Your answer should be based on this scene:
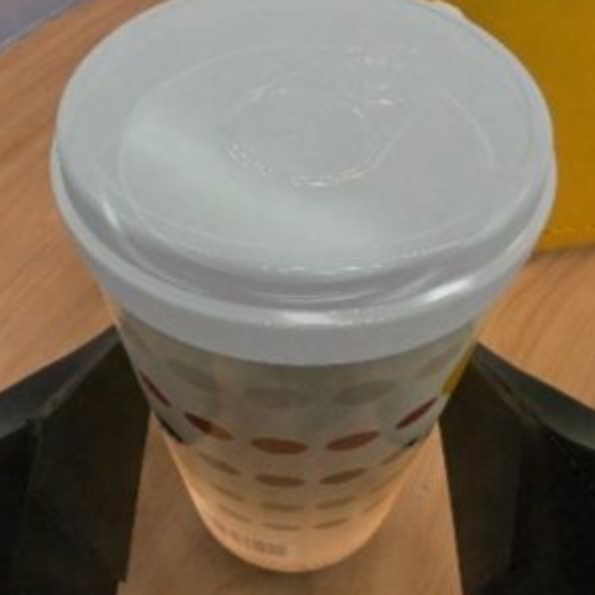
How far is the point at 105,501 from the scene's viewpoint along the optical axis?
0.353 feet

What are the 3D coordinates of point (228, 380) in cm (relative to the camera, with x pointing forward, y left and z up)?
(7.5, 0.8, -1.0)

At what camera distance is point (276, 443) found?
0.289ft

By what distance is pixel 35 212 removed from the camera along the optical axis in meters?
0.27

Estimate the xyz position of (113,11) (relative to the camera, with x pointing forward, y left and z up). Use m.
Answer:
(0.377, 0.123, 0.195)

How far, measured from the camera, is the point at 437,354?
0.08m

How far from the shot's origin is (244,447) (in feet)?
0.30

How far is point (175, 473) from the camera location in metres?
0.20

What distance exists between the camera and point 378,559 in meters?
0.18

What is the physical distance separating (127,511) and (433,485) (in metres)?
0.11

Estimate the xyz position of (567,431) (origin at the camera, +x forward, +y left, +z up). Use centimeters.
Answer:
(8.1, -3.9, -1.9)

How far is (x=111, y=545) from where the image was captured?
110 millimetres

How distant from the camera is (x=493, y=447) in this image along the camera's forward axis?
0.335ft

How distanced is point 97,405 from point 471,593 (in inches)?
3.24
